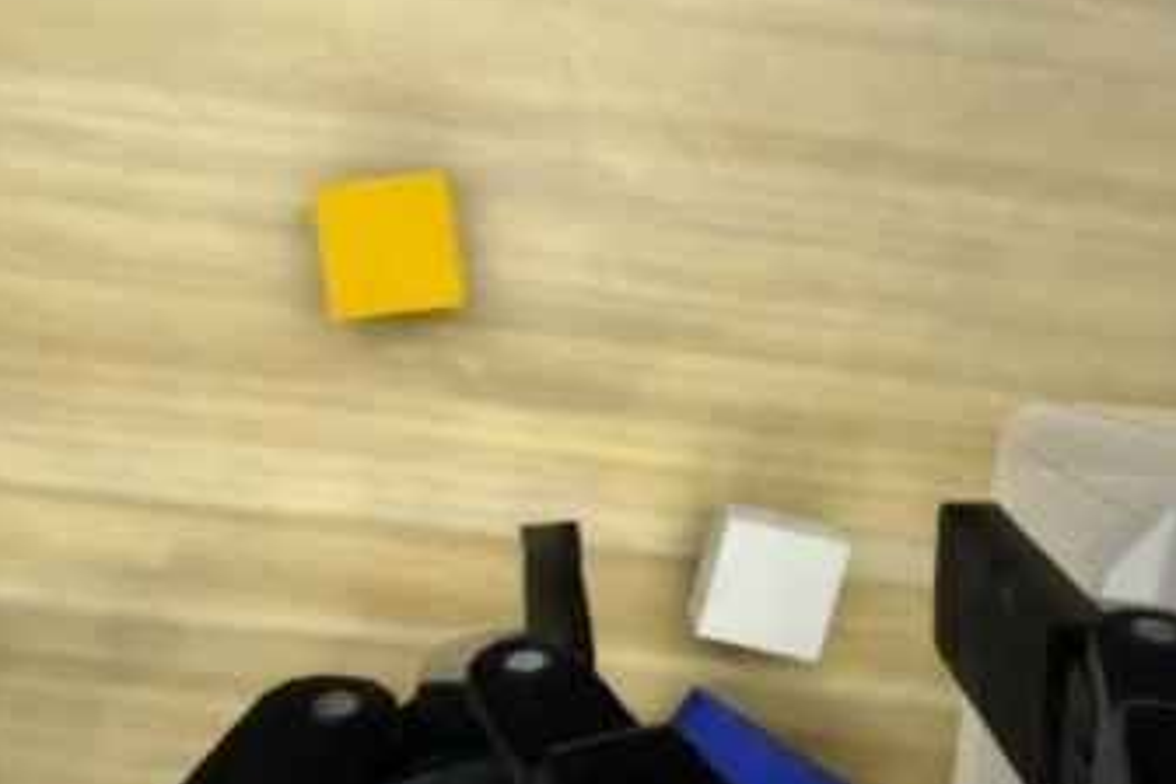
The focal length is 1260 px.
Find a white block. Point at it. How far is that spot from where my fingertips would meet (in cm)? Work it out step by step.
Where the fingertips would meet: pixel (753, 568), depth ≈ 17.1 cm
White block: pixel (757, 561), depth ≈ 31.7 cm
Ahead = object depth − fingertip depth = 31.7 − 17.1 = 14.6 cm
Right of the fingertips ≈ 2.6 cm
Down from the fingertips ≈ 1.1 cm
Distance = √(ahead² + right² + down²) = √(14.6² + 2.6² + 1.1²) = 14.9 cm
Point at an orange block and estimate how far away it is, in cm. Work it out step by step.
Location: (400, 239)
Edge pixels: (322, 253), (457, 236)
Size in the image = √((457 − 322)² + (253 − 236)²) = 136 px
Actual size ≈ 3.3 cm
Distance from the camera = focal length × actual size ÷ size in the image = 1260 × 3.3 ÷ 136 = 30.6 cm
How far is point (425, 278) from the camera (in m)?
0.30
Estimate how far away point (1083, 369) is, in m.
0.33
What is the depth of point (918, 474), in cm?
33.8
